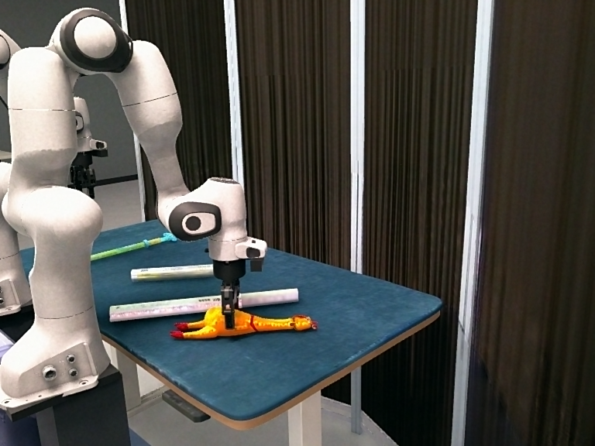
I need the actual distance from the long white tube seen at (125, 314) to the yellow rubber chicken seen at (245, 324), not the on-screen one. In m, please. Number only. 0.33
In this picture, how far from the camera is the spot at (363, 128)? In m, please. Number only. 1.68
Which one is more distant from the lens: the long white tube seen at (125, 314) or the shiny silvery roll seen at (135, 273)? shiny silvery roll
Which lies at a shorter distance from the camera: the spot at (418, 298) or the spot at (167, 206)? spot at (167, 206)
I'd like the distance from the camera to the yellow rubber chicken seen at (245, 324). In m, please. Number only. 1.21
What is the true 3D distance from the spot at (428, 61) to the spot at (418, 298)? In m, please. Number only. 0.63
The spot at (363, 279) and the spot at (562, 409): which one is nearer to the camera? spot at (562, 409)
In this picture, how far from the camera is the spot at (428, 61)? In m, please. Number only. 1.37
